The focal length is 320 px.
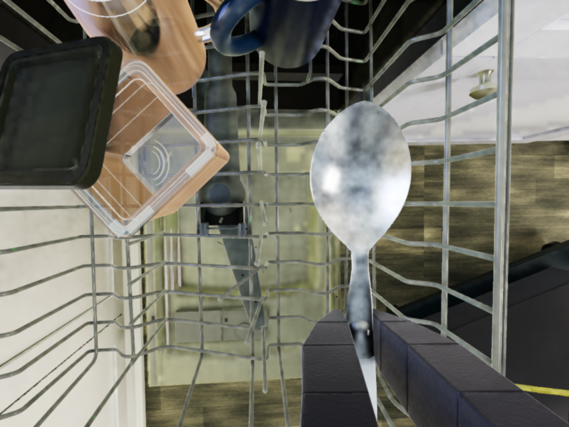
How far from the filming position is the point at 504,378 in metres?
0.084

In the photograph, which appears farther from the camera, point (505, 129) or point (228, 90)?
point (228, 90)

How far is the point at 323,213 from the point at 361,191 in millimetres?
21

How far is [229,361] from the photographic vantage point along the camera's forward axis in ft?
2.203

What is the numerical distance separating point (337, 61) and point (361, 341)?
2.351 ft

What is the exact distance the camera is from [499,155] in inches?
6.96

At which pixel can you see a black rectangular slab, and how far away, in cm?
(36, 139), 20.9 cm

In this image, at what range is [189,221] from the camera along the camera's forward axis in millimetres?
694

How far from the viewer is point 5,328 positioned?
0.459m

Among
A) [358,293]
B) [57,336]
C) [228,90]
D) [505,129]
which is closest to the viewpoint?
[358,293]

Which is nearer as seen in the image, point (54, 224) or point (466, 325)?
point (54, 224)

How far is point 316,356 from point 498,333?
141 millimetres

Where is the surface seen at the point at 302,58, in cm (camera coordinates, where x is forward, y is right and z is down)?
(28.6, 1.6, -13.9)

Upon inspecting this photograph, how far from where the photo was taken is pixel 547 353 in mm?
794

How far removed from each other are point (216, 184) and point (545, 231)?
1.149 m

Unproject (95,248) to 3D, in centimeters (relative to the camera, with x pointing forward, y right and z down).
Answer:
(71.3, -42.0, 7.7)

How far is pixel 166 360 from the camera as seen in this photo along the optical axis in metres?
0.659

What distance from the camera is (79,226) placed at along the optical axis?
652mm

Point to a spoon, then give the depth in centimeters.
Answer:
(367, 174), 14.1 centimeters
